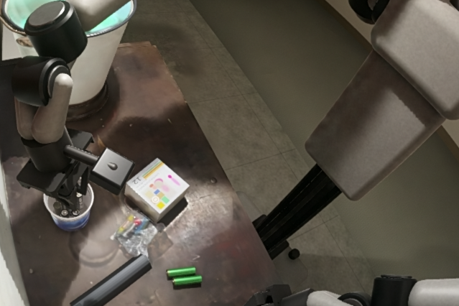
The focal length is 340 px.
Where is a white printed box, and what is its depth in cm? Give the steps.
Location: (159, 192)
Endpoints: (134, 210), (173, 171)
Apparent span = √((173 − 134)² + (210 − 171)²) = 55 px
True span ≈ 10.1 cm
Depth = focal length × true span ÷ apparent span = 340 × 10.1 ÷ 55 = 62.4 cm
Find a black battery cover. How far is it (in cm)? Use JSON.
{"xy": [114, 284], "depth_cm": 49.5}
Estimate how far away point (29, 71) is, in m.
0.341
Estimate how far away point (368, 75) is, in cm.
51.3
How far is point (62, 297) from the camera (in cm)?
47.0
